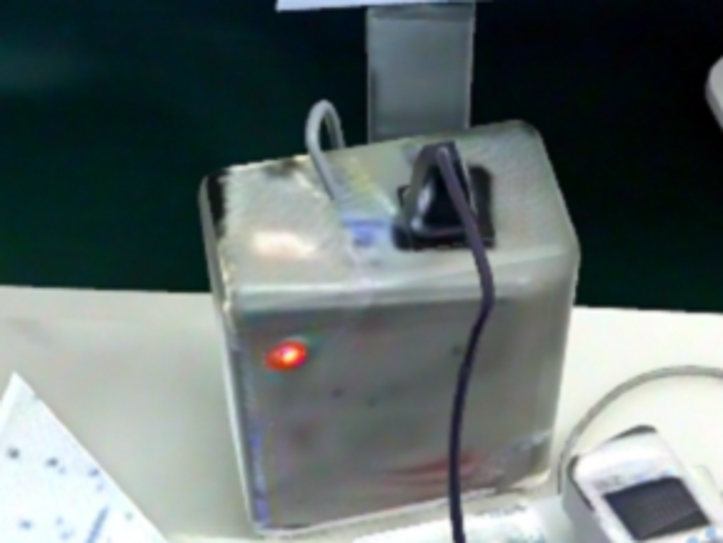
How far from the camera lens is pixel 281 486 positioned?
35.07 inches

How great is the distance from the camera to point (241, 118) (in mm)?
1124

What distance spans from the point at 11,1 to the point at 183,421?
37.3 cm

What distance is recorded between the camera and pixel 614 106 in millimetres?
1126

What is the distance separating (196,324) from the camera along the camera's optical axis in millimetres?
1025

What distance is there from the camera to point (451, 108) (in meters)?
0.83

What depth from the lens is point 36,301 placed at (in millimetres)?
1036

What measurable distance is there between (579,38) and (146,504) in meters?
0.44

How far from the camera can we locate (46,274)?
1.05 m

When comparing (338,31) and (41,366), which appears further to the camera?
(338,31)

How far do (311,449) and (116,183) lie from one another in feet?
0.98

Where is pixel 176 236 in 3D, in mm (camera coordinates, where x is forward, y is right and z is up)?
(1066, -115, 22)

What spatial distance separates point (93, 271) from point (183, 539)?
0.20 meters

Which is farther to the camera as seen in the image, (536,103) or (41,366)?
(536,103)

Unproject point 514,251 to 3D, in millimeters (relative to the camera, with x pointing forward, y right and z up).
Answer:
(785, 70, 9)

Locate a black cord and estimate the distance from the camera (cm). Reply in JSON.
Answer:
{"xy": [456, 539], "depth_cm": 75.4}

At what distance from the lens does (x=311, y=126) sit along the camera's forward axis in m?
0.79
